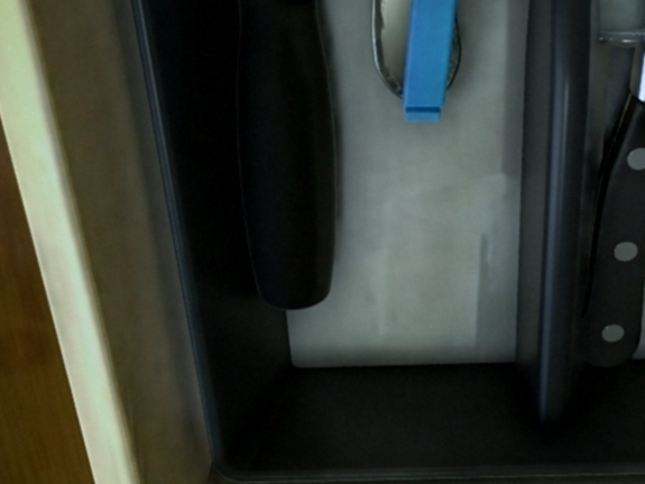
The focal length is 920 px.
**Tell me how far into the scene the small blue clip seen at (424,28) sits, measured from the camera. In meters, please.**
Roughly 0.26 m

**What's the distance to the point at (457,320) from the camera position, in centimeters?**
Roughly 32 cm

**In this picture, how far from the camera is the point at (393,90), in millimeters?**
Roughly 279 mm

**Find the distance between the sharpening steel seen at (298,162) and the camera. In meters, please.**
Roughly 0.27 m

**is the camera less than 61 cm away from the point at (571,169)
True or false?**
True

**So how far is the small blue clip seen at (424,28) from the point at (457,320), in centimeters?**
Roughly 11 cm

